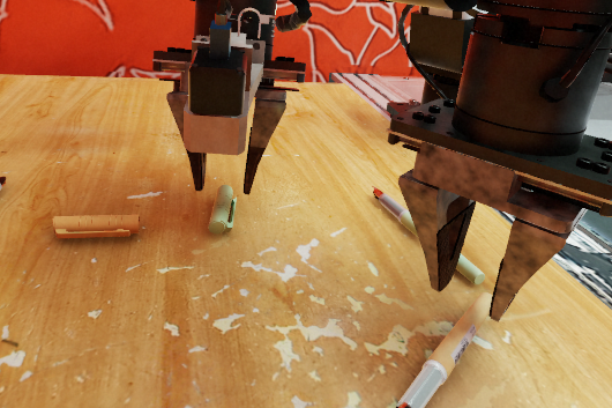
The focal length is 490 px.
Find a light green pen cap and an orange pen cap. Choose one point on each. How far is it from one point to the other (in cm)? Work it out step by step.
Light green pen cap: at (222, 222), depth ~ 34.8 cm
Orange pen cap: at (118, 223), depth ~ 33.7 cm
Gap in the image plane ~ 7.0 cm
Depth gap = 34.8 - 33.7 = 1.1 cm
Distance = sqrt(gap in the image plane**2 + depth gap**2) = sqrt(7.0**2 + 1.1**2) = 7.1 cm
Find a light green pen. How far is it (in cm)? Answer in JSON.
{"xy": [386, 202], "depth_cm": 40.1}
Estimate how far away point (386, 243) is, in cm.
35.9
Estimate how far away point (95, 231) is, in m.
0.331
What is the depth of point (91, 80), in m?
0.706
